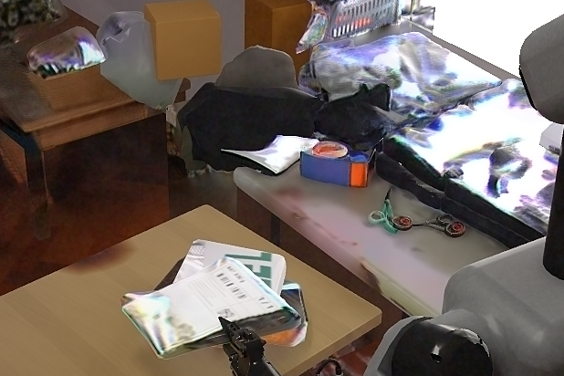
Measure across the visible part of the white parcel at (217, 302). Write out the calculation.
Actual size ≈ 23.3 cm
Edges: (133, 323), (271, 290)
Size in the image = sqrt((271 - 133)^2 + (323 - 290)^2) = 142 px
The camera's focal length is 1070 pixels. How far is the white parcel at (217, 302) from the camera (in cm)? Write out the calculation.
Distance from the camera = focal length * actual size / size in the image = 1070 * 23.3 / 142 = 175.6 cm
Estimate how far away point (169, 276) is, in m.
1.978
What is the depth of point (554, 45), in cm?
117.5
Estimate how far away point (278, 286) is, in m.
1.897
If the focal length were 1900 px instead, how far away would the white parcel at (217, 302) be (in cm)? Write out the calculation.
Distance from the camera = focal length * actual size / size in the image = 1900 * 23.3 / 142 = 311.8 cm
